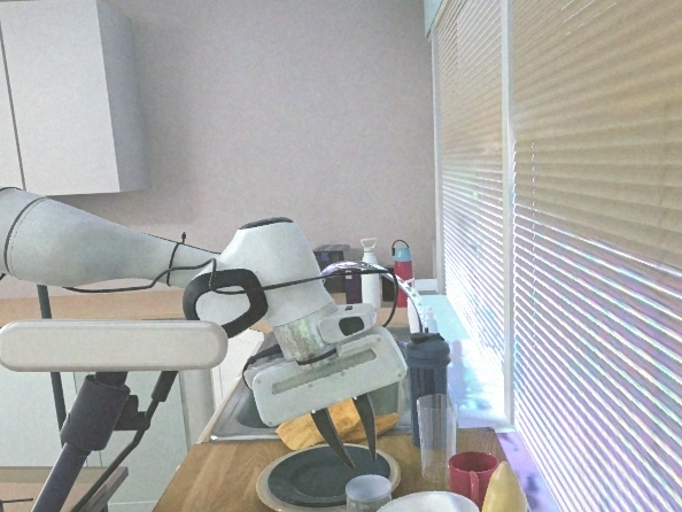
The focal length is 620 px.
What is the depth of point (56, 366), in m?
0.344
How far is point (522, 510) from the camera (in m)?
0.803
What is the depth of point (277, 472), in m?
1.139
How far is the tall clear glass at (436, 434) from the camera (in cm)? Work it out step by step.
Actual span ≈ 15.8 cm
Endpoints: (436, 393), (436, 482)
Span in the image = 482 - 393 = 89 px
Depth = focal length · actual span / span in the image = 620 · 15.8 / 89 = 110.1 cm
